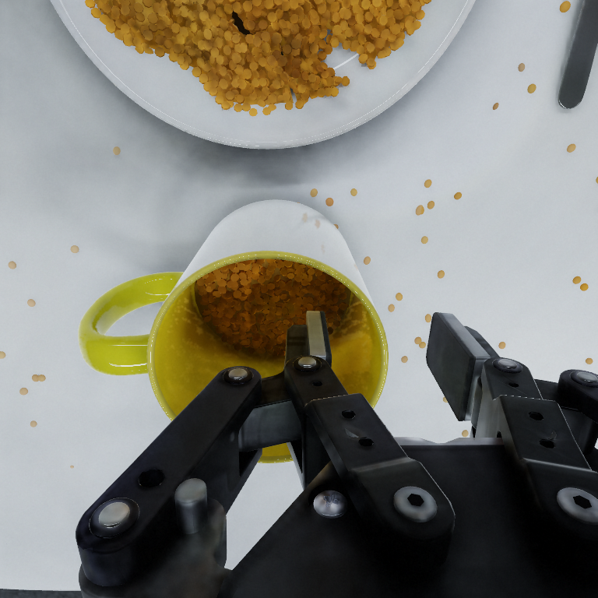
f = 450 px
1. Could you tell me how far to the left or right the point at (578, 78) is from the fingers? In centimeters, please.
right by 10.2 cm
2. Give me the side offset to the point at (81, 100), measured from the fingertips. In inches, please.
left by 5.1 in
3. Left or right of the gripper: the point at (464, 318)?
right
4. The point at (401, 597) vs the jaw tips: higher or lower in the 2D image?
lower
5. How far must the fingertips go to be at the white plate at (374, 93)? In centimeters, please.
roughly 10.6 cm
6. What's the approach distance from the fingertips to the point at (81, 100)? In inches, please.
roughly 3.1 in
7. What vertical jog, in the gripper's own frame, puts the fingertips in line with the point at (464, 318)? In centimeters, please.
down by 3.0 cm
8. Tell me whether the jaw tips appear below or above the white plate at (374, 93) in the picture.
below
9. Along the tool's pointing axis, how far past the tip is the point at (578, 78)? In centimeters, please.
roughly 7.6 cm
